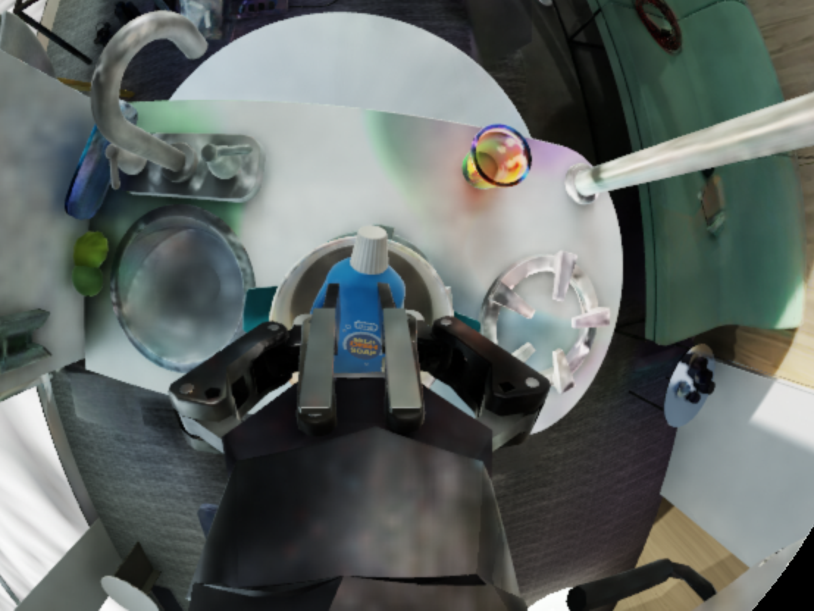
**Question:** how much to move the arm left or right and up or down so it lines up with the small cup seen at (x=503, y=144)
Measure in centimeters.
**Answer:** 12.4 cm right / 8.2 cm up.

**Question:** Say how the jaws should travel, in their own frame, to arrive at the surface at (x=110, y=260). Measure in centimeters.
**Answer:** 25.8 cm left / 2.4 cm down / 12.1 cm forward.

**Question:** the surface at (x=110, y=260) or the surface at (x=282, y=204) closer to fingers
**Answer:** The surface at (x=282, y=204).

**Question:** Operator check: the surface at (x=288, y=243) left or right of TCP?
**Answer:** Left.

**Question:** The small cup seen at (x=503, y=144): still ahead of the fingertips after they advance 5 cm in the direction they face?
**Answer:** Yep.

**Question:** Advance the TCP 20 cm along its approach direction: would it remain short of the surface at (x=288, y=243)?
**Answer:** Nope.

